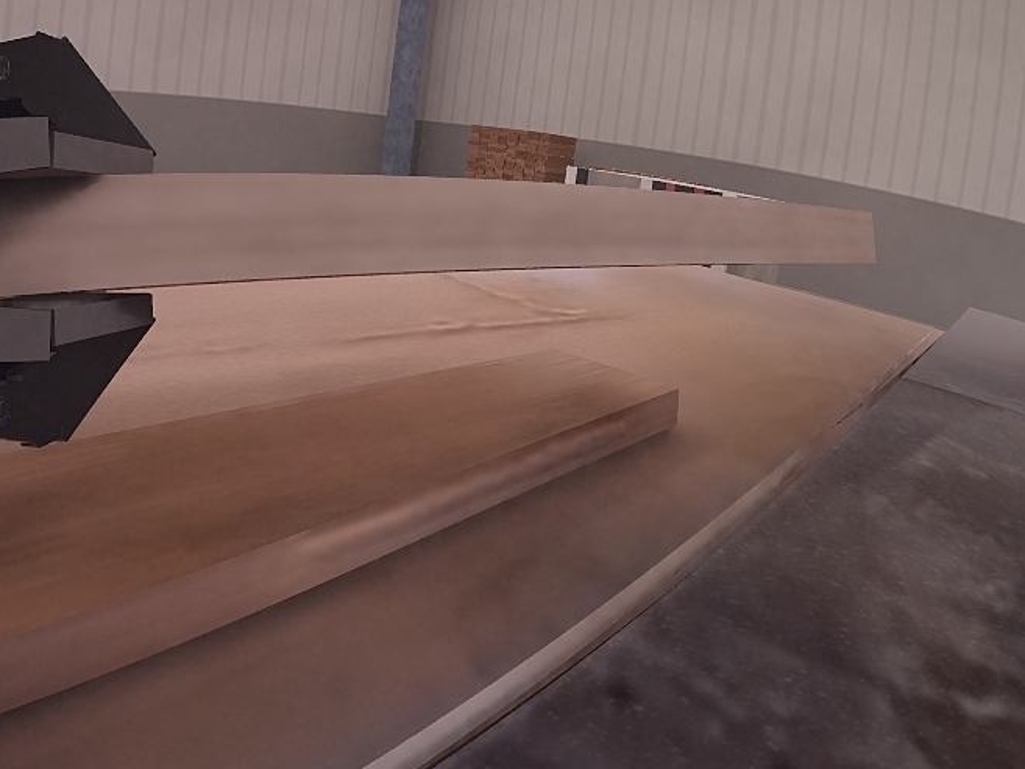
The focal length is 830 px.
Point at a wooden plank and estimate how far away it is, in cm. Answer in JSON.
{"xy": [133, 239], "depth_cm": 14.2}
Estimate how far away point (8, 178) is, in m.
0.129
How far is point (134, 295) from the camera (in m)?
0.155
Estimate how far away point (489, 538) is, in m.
0.302
